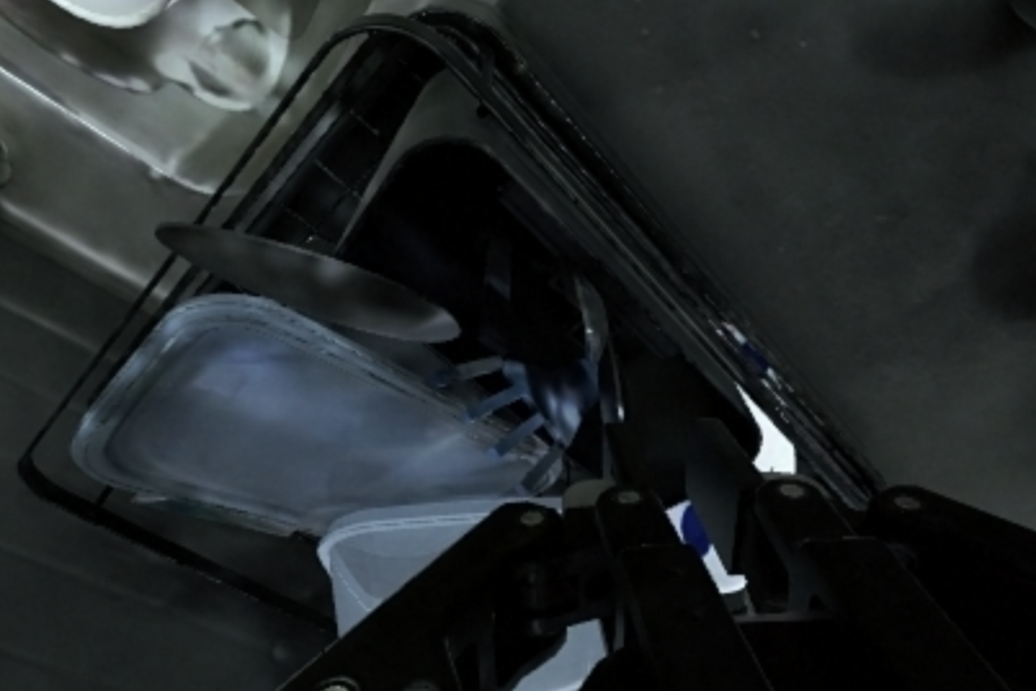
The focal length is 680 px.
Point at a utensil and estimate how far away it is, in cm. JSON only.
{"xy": [266, 259], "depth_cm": 13.7}
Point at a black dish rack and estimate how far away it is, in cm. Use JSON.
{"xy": [462, 24], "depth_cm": 23.9}
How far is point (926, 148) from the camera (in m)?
0.30
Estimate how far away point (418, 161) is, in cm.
27.0
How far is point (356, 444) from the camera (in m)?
0.30
